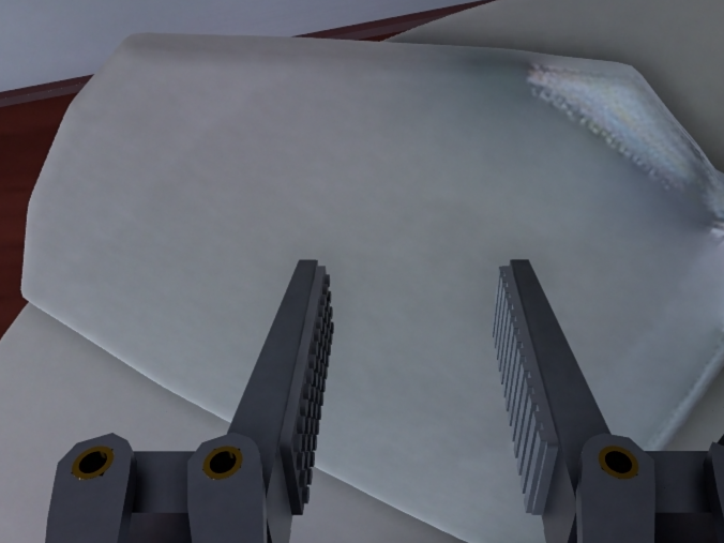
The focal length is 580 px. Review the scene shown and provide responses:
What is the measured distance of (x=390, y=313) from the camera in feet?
0.697

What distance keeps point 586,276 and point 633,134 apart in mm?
51

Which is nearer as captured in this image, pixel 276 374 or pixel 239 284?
pixel 276 374

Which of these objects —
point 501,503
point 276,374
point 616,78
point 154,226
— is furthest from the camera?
point 501,503

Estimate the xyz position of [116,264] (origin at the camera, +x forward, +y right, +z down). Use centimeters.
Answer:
(21.7, -8.9, -0.3)

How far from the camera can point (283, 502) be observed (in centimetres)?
10.6

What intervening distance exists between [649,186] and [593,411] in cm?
11.7

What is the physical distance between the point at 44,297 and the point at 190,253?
0.199 feet

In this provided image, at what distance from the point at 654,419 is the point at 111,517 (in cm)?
19.7

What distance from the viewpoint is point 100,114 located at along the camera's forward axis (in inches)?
7.88

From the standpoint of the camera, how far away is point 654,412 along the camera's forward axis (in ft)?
0.705

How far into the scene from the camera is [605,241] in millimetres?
197

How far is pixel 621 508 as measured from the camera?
8.3 cm

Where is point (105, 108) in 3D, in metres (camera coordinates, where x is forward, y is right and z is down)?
(0.200, -0.086, -0.055)

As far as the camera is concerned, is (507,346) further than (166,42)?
No

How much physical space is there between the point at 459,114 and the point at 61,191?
0.464ft

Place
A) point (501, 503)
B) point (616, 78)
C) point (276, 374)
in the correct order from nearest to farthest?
1. point (276, 374)
2. point (616, 78)
3. point (501, 503)

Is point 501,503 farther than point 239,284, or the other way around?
point 501,503

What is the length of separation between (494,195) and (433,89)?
0.042 metres

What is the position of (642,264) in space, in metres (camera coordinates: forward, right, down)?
(0.198, 0.099, -0.003)

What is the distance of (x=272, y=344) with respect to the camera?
0.397 ft

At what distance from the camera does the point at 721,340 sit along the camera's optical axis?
0.205 m

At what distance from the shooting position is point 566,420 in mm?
101
